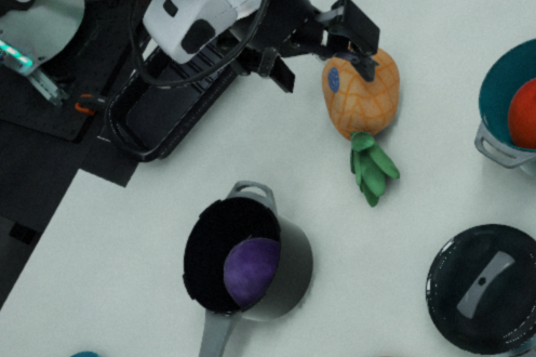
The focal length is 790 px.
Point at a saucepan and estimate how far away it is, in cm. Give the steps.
Location: (256, 223)
Edge pixels: (187, 243), (265, 321)
Apparent span = sqrt((265 - 187)^2 + (321 - 243)^2) = 110 px
Real span ≈ 11.0 cm
Distance from the camera = focal length * real span / apparent span = 790 * 11.0 / 110 = 79.0 cm
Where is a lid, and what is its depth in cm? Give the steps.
Location: (490, 283)
Edge pixels: (490, 224), (490, 354)
Apparent span = 354 - 224 = 130 px
Real span ≈ 11.2 cm
Distance from the camera = focal length * real span / apparent span = 790 * 11.2 / 130 = 68.1 cm
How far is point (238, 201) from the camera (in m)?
0.797
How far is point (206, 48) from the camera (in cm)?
107.0
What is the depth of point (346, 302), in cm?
77.5
